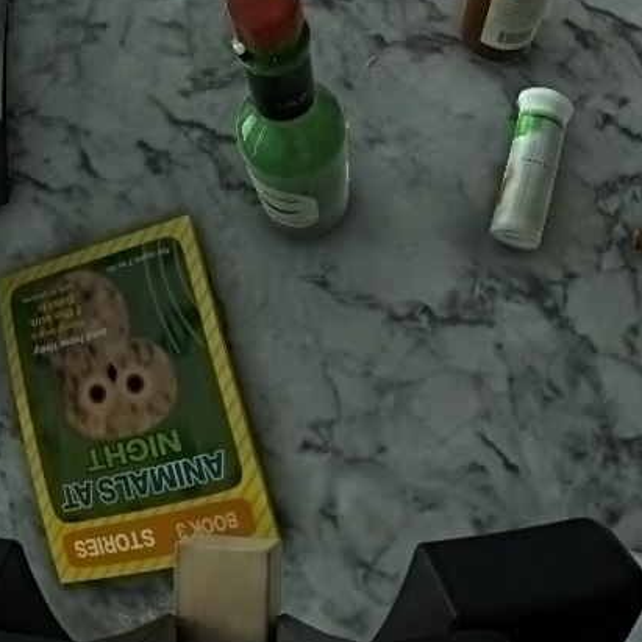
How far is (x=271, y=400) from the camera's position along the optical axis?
0.316m

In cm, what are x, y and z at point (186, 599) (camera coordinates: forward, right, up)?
(13.9, -3.2, -7.3)

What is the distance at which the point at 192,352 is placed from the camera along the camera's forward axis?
311 millimetres

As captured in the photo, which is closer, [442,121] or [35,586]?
[35,586]

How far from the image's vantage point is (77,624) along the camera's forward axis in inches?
11.80

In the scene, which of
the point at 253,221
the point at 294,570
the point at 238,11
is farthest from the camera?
the point at 253,221

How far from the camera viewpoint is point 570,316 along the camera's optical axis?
31.5 cm

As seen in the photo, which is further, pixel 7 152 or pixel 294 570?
pixel 7 152

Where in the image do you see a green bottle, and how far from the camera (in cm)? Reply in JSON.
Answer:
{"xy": [308, 166], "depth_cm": 23.6}

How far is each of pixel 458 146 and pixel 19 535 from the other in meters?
0.351

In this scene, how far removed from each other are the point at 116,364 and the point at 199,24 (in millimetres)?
231

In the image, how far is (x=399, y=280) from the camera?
1.059 feet

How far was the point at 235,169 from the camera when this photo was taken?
0.336 m

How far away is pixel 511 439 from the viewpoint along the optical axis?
0.307 m

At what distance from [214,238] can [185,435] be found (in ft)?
0.369

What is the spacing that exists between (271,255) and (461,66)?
170 millimetres

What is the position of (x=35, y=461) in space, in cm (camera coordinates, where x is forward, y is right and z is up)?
(30.5, -16.0, -8.6)

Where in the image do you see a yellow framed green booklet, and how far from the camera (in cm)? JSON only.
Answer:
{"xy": [105, 370], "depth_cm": 31.1}

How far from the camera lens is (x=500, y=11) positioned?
0.946ft
